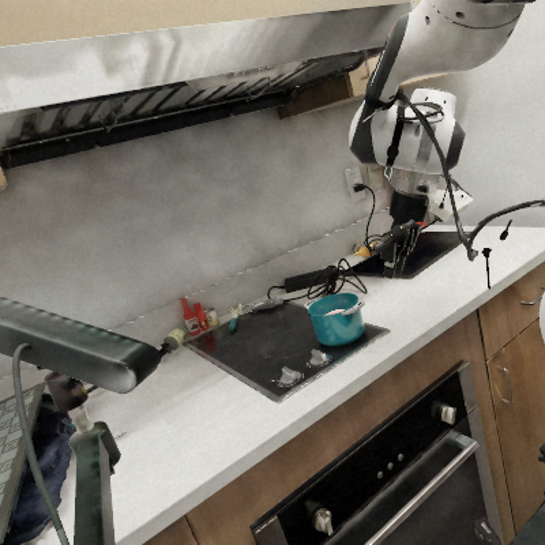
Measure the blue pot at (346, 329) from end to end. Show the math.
Real span ~ 10.6 cm
Edge pixels: (313, 324), (362, 315)
Apparent span = sqrt((362 - 313)**2 + (324 - 315)**2) = 50 px
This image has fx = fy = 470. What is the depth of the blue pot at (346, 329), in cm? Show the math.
Depth = focal length * real span / apparent span = 470 * 10.6 / 50 = 99.6 cm
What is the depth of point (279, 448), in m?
0.818
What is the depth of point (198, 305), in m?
1.294
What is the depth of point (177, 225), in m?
1.286
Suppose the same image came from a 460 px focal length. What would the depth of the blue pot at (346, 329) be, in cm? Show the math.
Depth = focal length * real span / apparent span = 460 * 10.6 / 50 = 97.5 cm
